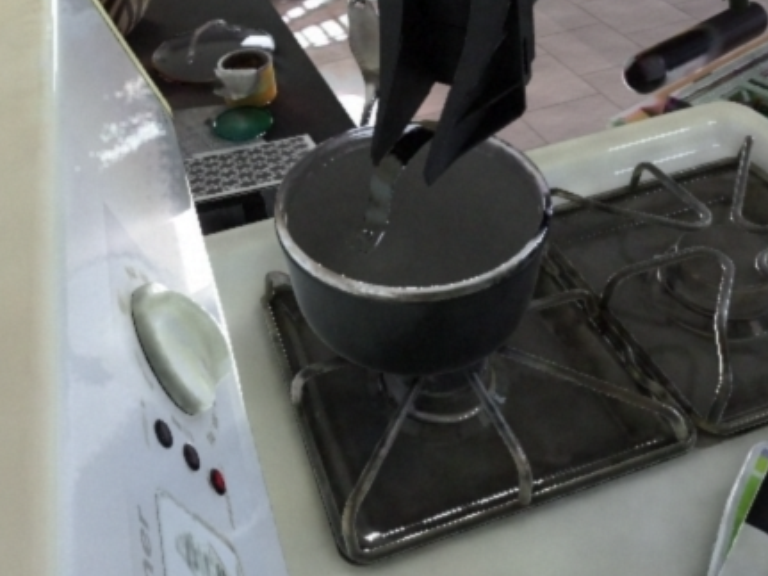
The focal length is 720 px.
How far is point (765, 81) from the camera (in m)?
0.84
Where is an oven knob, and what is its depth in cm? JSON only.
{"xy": [191, 382], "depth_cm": 24.2}
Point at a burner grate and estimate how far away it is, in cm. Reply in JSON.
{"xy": [558, 491], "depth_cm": 41.0}
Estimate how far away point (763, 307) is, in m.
0.52
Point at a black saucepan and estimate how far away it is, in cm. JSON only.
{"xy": [439, 346], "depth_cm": 40.9}
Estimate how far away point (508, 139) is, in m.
2.21
